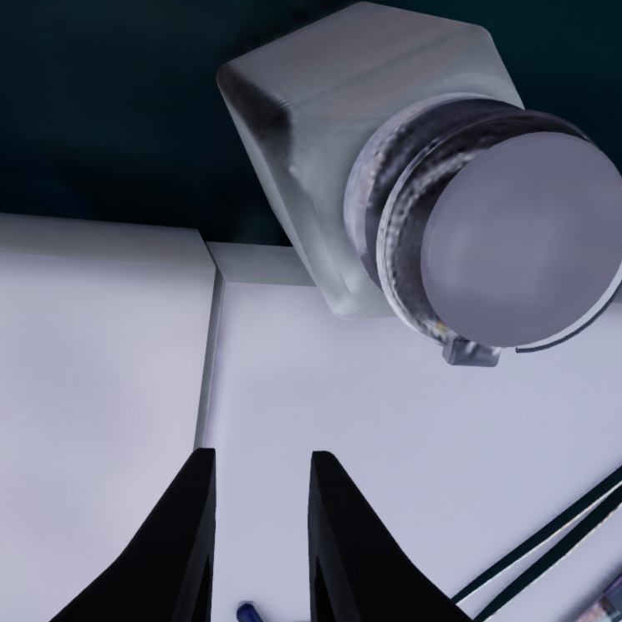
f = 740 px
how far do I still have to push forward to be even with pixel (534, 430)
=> The fingertips would draw level with pixel (534, 430) after a forward move of 97 millimeters.
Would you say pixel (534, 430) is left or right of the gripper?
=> Relative to my fingers, pixel (534, 430) is on my right.
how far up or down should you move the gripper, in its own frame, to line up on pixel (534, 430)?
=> In the tool frame, the vertical correction needed to align with pixel (534, 430) is 72 millimeters down.
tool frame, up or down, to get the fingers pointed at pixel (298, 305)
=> For pointing at pixel (298, 305), the required vertical shift in the gripper's own frame is down.
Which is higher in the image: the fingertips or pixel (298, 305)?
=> In the image, pixel (298, 305) appears higher than the fingertips.
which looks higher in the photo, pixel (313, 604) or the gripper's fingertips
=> In the photo, the gripper's fingertips appear higher than pixel (313, 604).
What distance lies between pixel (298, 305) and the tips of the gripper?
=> The gap from the gripper tips to pixel (298, 305) is around 92 millimeters.
